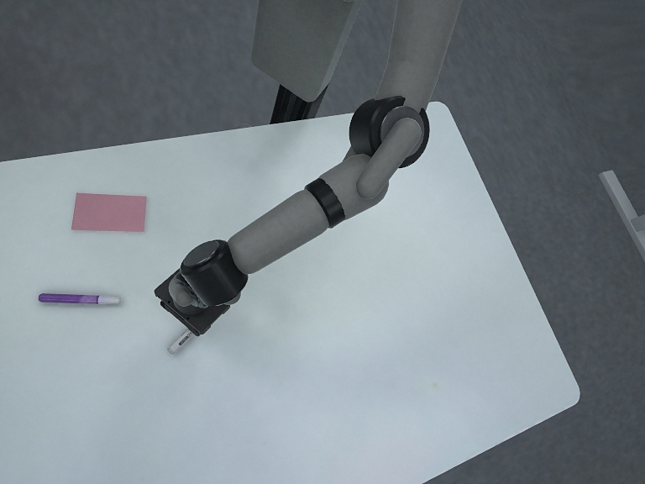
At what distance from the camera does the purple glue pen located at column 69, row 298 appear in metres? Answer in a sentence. In camera coordinates, the purple glue pen located at column 69, row 298 has a depth of 0.718 metres.
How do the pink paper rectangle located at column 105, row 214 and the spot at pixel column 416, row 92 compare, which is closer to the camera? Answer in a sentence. Of the pink paper rectangle located at column 105, row 214 and the spot at pixel column 416, row 92, the lower depth value goes to the spot at pixel column 416, row 92.
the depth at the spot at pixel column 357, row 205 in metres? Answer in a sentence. The camera is separated from the spot at pixel column 357, row 205 by 0.523 metres.
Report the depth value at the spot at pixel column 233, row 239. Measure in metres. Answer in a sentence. The spot at pixel column 233, row 239 has a depth from the camera of 0.502 metres.
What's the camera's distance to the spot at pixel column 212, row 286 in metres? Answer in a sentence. The range from the camera to the spot at pixel column 212, row 286 is 0.481 metres.
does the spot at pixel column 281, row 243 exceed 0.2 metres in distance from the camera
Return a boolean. true
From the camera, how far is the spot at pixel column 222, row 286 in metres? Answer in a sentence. In this image, the depth of the spot at pixel column 222, row 286 is roughly 0.485 metres.
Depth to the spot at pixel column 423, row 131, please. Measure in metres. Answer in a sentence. The z-distance from the camera to the spot at pixel column 423, row 131 is 0.527 metres.
